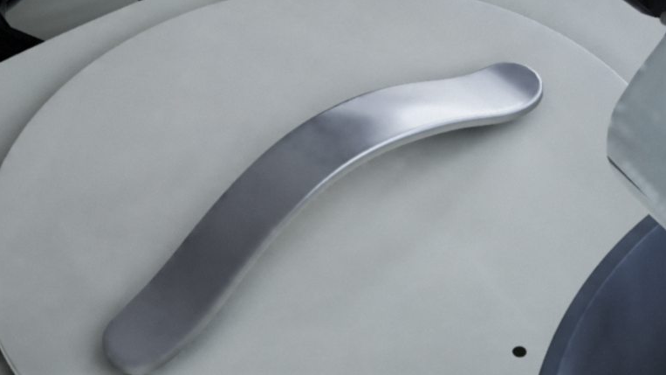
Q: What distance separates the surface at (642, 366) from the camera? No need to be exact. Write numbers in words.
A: forty-six centimetres
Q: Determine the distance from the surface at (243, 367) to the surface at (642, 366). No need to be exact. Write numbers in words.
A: thirteen centimetres
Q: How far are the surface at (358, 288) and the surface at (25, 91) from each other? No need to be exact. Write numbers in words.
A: fourteen centimetres
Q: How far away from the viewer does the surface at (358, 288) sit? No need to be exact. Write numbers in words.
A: fifty-eight centimetres
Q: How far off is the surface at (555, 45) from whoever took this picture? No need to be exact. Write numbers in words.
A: sixty-four centimetres
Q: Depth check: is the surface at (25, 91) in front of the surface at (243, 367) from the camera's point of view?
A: no
